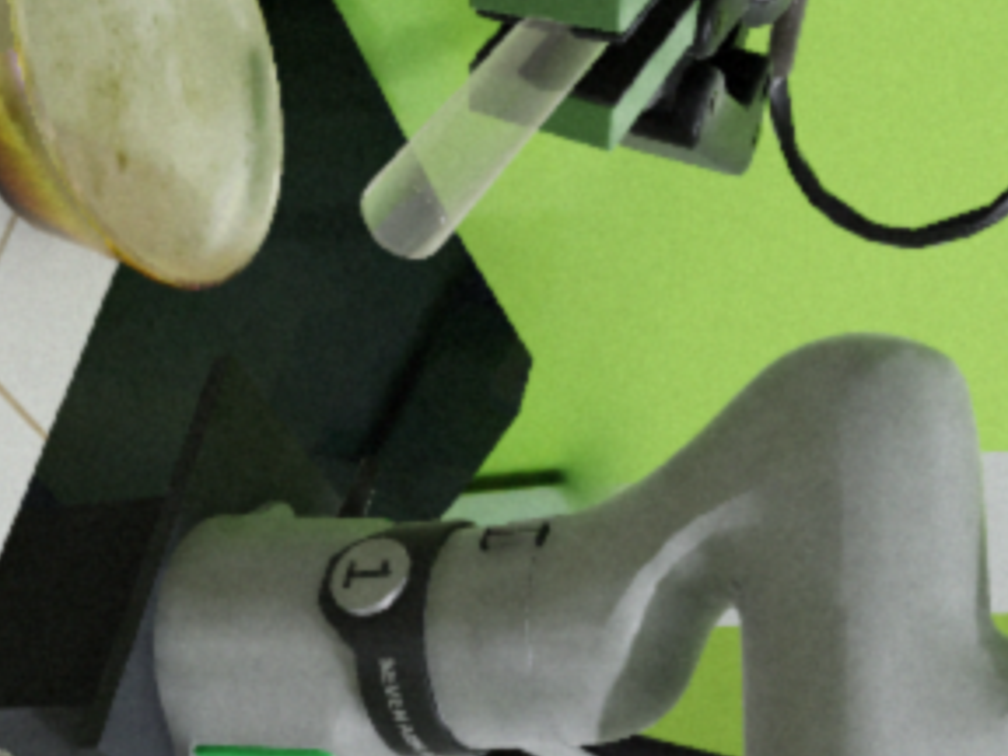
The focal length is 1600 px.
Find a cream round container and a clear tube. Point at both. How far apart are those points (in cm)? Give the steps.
Cream round container: pixel (92, 92), depth ≈ 69.1 cm
Clear tube: pixel (502, 99), depth ≈ 20.5 cm
Difference across the image ≈ 23.7 cm
Depth difference = 69.1 − 20.5 = 48.6 cm
Total distance = √(difference across the image² + depth difference²) = √(23.7² + 48.6²) = 54.1 cm
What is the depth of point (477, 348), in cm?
127.3
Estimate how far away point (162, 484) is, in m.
1.53
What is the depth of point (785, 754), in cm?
67.5
